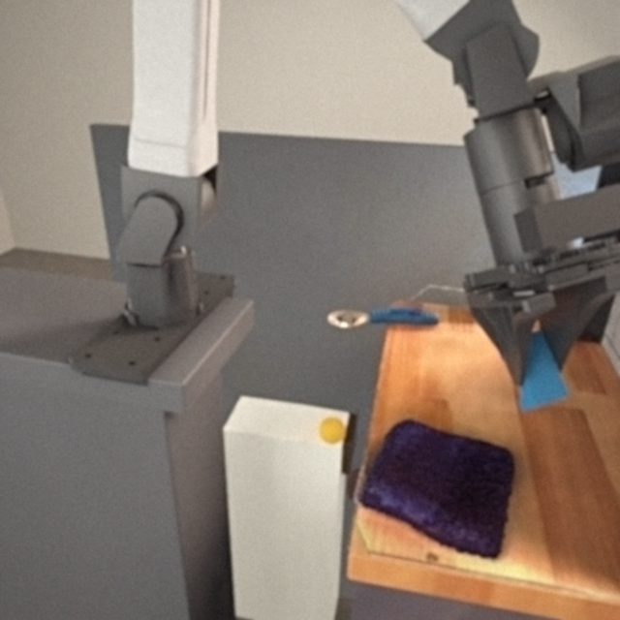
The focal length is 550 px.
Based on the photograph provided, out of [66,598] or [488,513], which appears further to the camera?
[66,598]

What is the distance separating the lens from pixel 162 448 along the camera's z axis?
49.8 cm

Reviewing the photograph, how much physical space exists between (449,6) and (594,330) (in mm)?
424

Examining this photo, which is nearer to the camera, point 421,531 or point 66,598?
point 421,531

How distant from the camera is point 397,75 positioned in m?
2.122

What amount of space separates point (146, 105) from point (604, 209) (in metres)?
0.322

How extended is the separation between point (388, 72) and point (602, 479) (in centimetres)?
199.1

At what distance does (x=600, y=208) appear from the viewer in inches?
12.47

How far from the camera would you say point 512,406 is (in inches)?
20.57

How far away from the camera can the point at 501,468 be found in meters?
0.428

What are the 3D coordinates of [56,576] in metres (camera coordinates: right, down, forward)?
(-0.293, 0.309, 0.636)

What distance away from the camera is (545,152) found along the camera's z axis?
1.282 ft

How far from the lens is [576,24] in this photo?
190.7 cm

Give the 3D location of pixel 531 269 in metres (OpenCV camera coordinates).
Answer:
(0.149, -0.027, 0.369)

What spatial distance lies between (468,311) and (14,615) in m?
0.698

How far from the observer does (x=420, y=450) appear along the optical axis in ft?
1.467

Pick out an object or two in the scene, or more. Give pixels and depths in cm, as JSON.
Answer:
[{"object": "blue toy", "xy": [542, 386], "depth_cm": 44.6}, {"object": "folded purple cloth", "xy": [449, 470], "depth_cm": 42.7}, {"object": "spoon", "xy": [399, 313], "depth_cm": 65.4}]

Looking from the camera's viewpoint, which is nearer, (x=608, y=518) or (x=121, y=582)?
(x=608, y=518)
